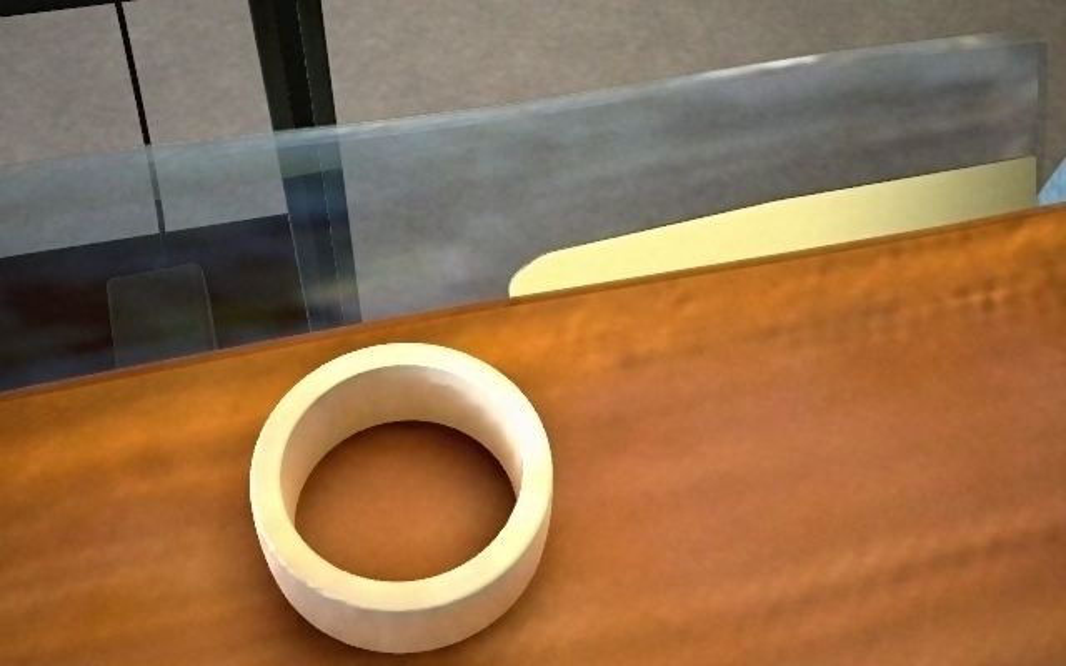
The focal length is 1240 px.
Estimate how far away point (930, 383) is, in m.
0.199
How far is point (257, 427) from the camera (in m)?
0.190
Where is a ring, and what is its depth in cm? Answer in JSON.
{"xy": [483, 402], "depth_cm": 17.8}
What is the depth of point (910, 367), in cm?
20.1
